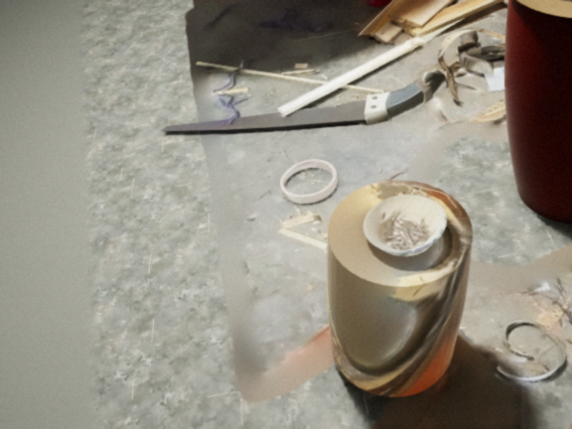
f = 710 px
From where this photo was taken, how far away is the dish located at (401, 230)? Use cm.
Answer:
Depth: 72.3 centimetres.
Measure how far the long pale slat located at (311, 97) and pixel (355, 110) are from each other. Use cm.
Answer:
Straight line: 9.0 centimetres.
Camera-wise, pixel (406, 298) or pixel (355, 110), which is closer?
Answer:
That's pixel (406, 298).
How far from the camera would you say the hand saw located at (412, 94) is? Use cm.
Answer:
Estimated at 121.5 centimetres.
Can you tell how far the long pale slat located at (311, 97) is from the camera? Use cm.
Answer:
Close to 127.6 centimetres.
